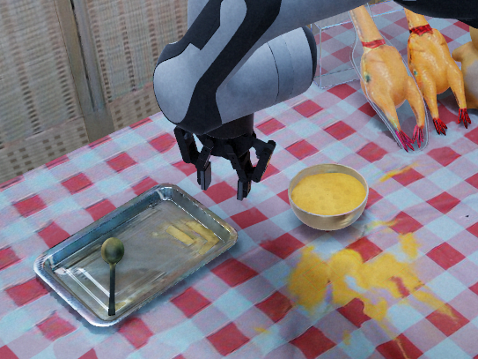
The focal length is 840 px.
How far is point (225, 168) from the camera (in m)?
1.352
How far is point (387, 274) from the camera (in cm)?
115.1
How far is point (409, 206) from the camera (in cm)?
125.2
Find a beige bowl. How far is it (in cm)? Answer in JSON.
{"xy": [348, 217], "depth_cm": 117.7}
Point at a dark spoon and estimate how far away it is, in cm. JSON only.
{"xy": [117, 251], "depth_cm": 121.4}
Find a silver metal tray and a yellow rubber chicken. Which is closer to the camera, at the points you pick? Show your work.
Silver metal tray: at (180, 237), depth: about 123.4 cm
Yellow rubber chicken: at (376, 62), depth: about 136.3 cm
Depths: 123.4 < 136.3
Closer: silver metal tray
